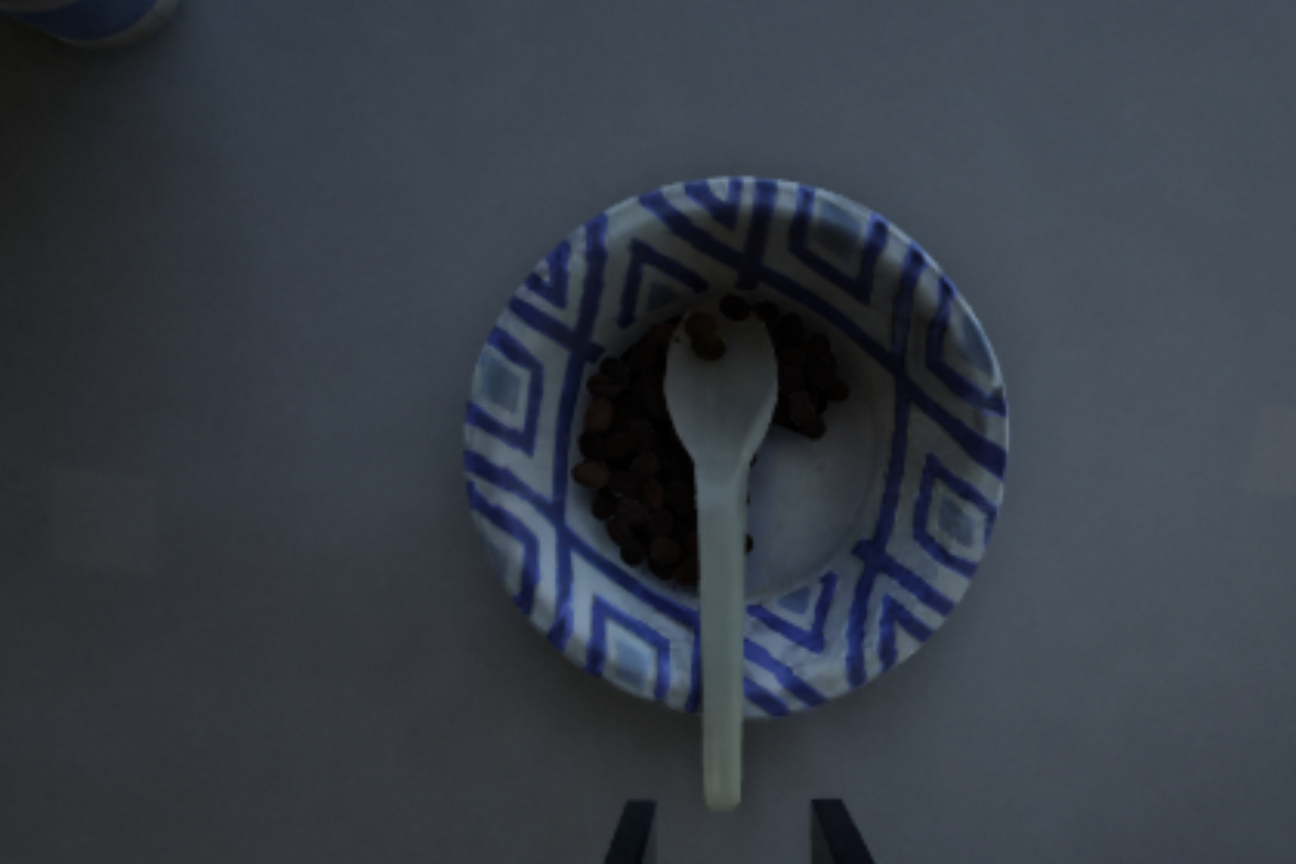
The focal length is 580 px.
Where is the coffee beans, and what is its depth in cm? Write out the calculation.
Position in the image: (627, 498)
Opposite edges: (584, 432), (647, 516)
Apparent size = √((647 − 584)² + (516 − 432)²) = 105 px
Actual size ≈ 3.4 cm
Depth = focal length × actual size / apparent size = 580 × 3.4 / 105 = 18.8 cm
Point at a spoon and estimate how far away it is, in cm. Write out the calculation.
Position in the image: (711, 427)
Opposite edges: (720, 300), (720, 811)
Apparent size = 811 − 300 = 511 px
Actual size ≈ 15.1 cm
Depth = focal length × actual size / apparent size = 580 × 15.1 / 511 = 17.1 cm
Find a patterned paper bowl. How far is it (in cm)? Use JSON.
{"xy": [939, 458], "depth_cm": 17.1}
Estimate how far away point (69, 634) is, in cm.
20.3
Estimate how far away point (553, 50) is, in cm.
18.2
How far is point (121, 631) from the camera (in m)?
0.203
